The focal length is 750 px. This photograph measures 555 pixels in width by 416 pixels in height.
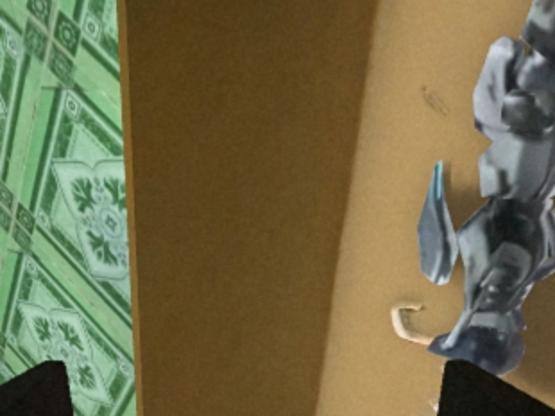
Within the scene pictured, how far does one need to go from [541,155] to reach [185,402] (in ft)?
0.448

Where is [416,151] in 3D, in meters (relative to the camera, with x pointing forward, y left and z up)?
(0.270, -0.049, 0.019)

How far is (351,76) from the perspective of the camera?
0.258 m

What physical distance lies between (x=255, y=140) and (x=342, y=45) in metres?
0.047

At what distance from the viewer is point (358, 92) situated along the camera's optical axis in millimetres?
267

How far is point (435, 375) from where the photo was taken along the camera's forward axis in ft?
0.993

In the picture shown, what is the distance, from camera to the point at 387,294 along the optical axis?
0.993 ft

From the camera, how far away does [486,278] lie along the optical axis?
25.2 cm

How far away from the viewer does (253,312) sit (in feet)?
0.864

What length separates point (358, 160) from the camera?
0.287 metres

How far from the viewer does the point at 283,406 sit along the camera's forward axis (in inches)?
12.60

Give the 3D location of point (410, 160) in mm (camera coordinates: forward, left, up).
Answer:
(273, -48, 16)

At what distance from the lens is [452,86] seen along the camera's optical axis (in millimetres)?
253

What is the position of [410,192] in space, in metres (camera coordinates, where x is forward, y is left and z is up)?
(0.278, -0.049, 0.005)
